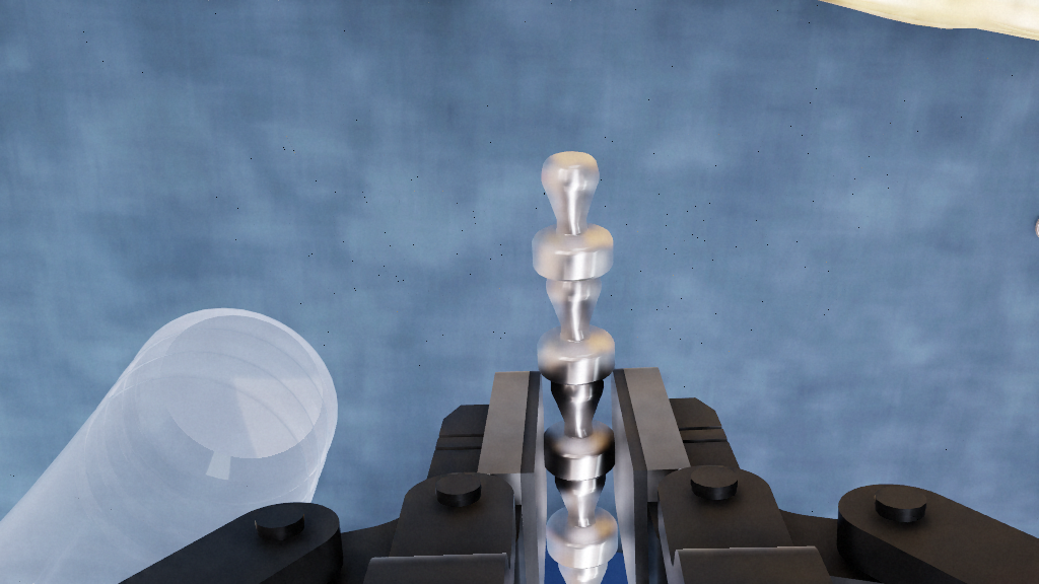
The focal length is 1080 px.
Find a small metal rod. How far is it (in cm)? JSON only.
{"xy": [590, 256], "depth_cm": 14.1}
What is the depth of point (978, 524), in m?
0.106
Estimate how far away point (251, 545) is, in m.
0.109
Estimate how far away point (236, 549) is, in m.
0.108
